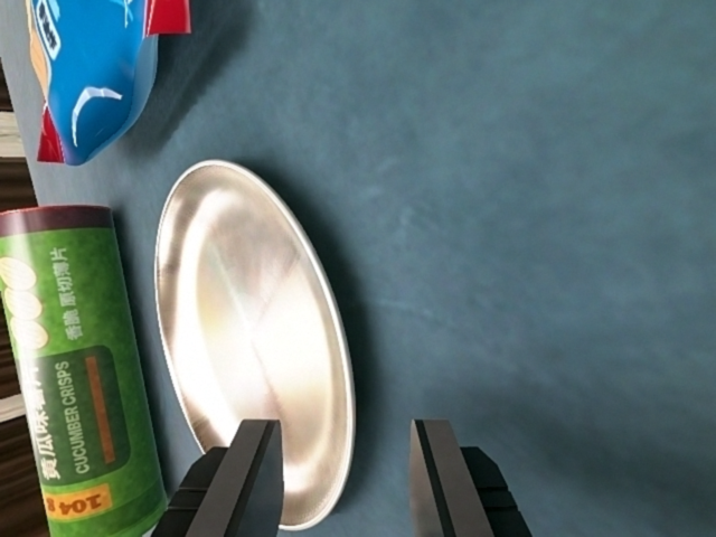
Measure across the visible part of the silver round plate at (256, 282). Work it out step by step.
Actual span: about 13.8 cm
Edge pixels: (209, 160), (301, 530)
Apparent span = sqrt((301 - 209)^2 + (530 - 160)^2) = 381 px
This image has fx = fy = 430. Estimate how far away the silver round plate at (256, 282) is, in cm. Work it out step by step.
Distance from the camera = focal length * actual span / apparent span = 430 * 13.8 / 381 = 15.6 cm
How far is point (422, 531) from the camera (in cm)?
7.4
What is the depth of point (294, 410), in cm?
16.0
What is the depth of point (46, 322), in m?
0.244
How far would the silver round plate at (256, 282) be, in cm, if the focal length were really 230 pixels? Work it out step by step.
Distance from the camera = focal length * actual span / apparent span = 230 * 13.8 / 381 = 8.3 cm
